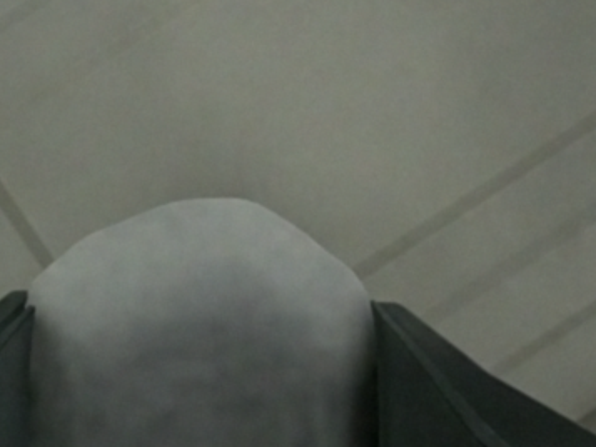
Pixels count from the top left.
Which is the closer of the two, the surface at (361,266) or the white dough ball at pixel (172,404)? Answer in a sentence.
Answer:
The white dough ball at pixel (172,404) is the nearer one.
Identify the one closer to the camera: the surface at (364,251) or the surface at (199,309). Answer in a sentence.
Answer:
That would be the surface at (199,309).
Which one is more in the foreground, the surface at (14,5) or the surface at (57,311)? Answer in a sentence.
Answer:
That would be the surface at (57,311).
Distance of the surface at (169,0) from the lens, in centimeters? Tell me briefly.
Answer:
Approximately 22.3 cm.
